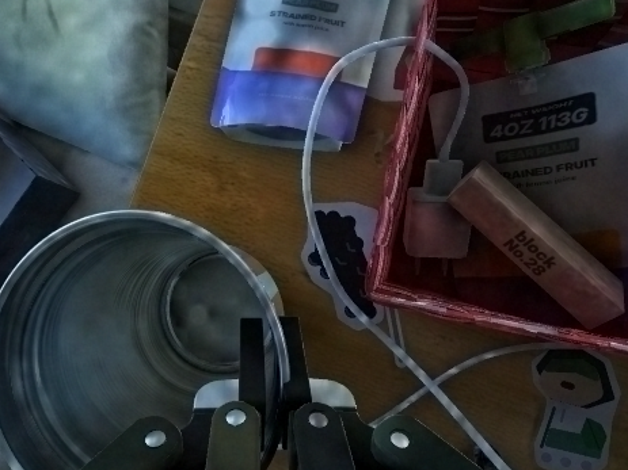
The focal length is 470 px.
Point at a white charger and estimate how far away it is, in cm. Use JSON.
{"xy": [426, 209], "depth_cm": 20.9}
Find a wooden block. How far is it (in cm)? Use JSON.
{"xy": [583, 282], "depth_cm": 17.7}
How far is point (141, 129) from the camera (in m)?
0.829
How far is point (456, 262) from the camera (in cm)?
23.1
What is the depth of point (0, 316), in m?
0.144
